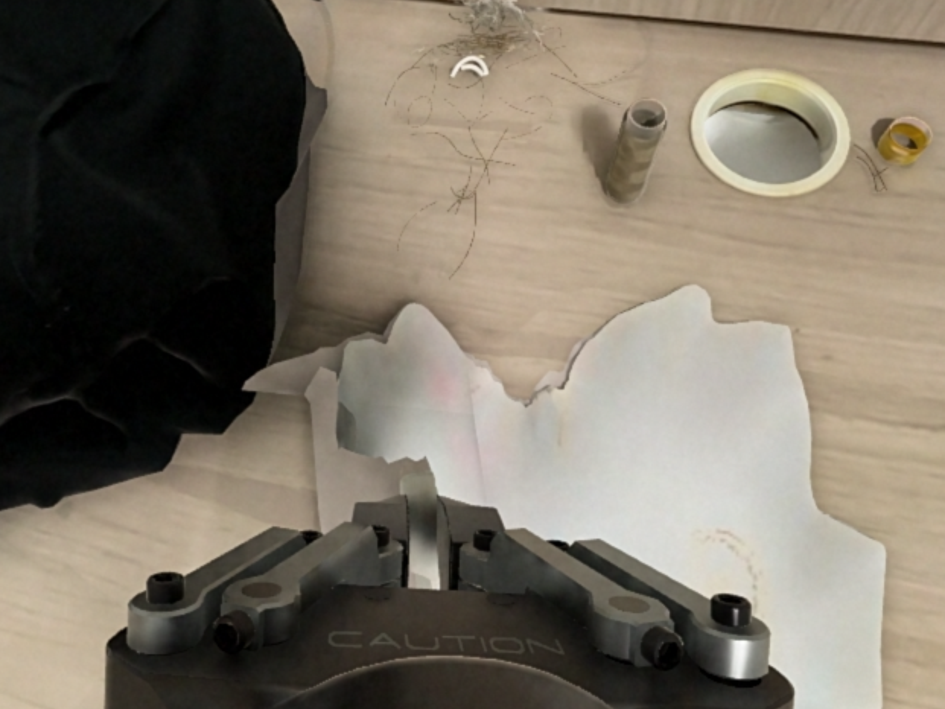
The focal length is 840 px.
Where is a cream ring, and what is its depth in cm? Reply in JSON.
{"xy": [740, 84], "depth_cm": 41.7}
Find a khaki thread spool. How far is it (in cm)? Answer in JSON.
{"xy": [642, 122], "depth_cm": 36.2}
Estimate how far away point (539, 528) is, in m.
0.338
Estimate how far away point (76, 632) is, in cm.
35.1
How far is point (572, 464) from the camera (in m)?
0.347
